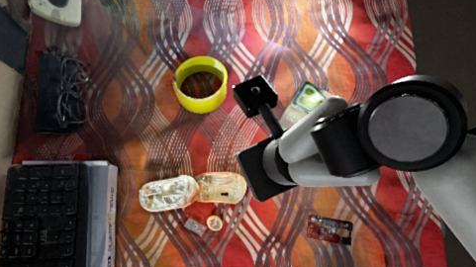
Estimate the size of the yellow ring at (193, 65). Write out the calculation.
Real size ≈ 9.9 cm
Edge pixels: (199, 56), (199, 112)
Size in pixels = 112 − 56 = 56 px
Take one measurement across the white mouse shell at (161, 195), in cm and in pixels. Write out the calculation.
Real size ≈ 10.4 cm
Edge pixels: (139, 200), (199, 187)
Size in pixels = √((199 − 139)² + (200 − 187)²) = 61 px
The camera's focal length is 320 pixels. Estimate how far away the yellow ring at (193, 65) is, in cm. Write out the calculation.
Depth = focal length × real size ÷ size in pixels = 320 × 9.9 ÷ 56 = 56.6 cm
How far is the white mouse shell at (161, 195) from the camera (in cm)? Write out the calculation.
Depth = focal length × real size ÷ size in pixels = 320 × 10.4 ÷ 61 = 54.6 cm
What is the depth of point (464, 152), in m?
0.207
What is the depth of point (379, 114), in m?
0.221
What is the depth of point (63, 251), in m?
0.495
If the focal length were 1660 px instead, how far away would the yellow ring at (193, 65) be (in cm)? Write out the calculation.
Depth = focal length × real size ÷ size in pixels = 1660 × 9.9 ÷ 56 = 293.5 cm
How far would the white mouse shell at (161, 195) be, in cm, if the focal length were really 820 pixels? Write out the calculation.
Depth = focal length × real size ÷ size in pixels = 820 × 10.4 ÷ 61 = 139.8 cm
